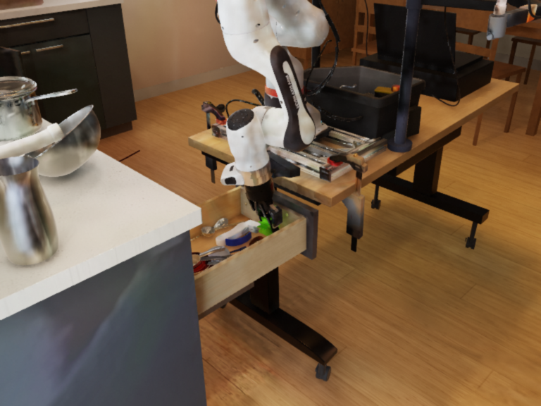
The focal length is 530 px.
how far is the surface at <292, 304> from the surface at <439, 309> in real life
A: 0.59 m
B: 0.28 m
C: 1.23 m
D: 2.58 m
Answer: A
Using depth, how far is the surface at <7, 124> from the surface at <470, 216>?
A: 0.88 m
B: 4.15 m
C: 1.92 m
D: 9.00 m
Answer: C
what depth is the surface at <292, 304> at
A: 1.27 m
B: 3.62 m
C: 2.15 m
D: 0.75 m
Answer: C
